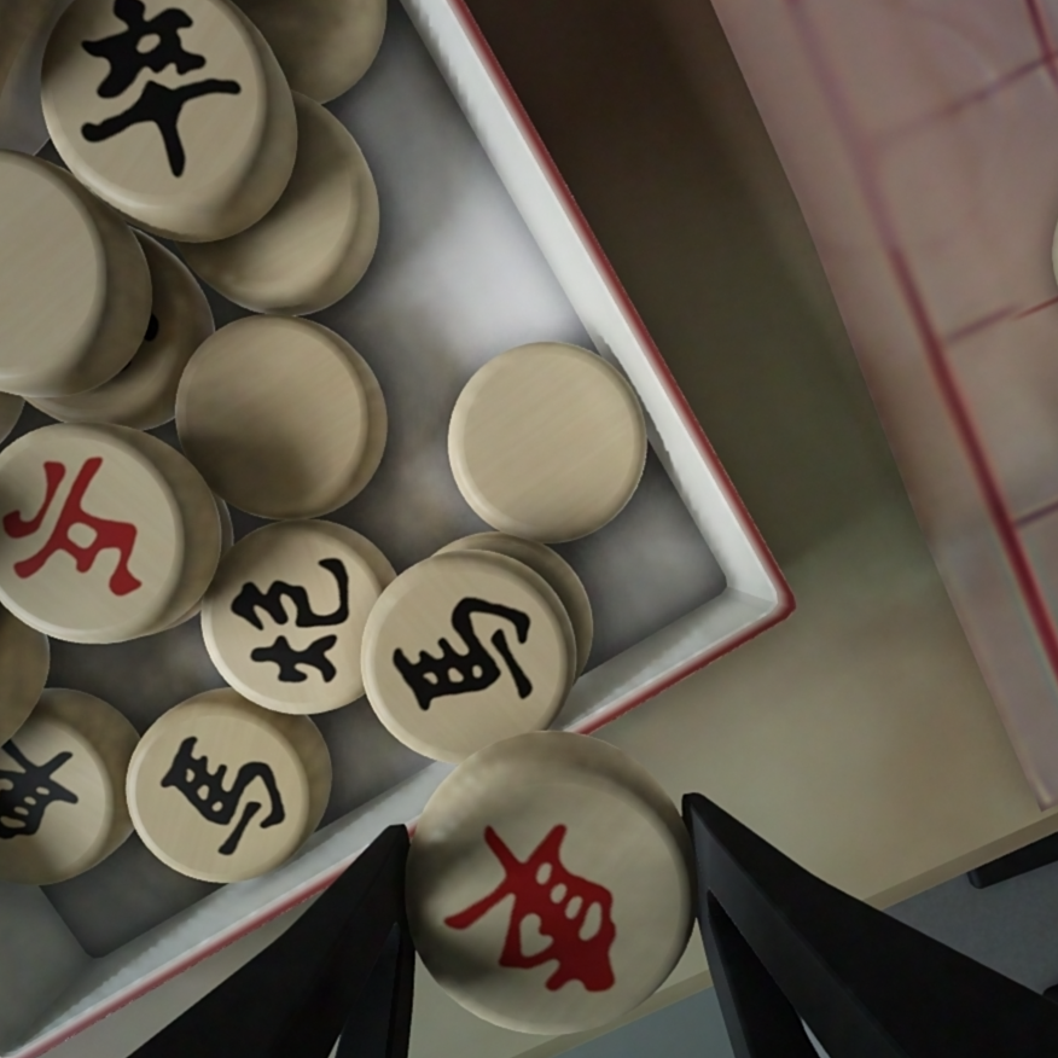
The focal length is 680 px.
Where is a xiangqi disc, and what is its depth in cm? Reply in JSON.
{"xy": [253, 426], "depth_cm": 15.1}
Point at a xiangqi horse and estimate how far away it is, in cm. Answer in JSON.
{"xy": [234, 804], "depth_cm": 15.9}
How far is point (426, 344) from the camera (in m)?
0.166
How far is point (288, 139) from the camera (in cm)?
13.7
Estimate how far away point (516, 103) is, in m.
0.131
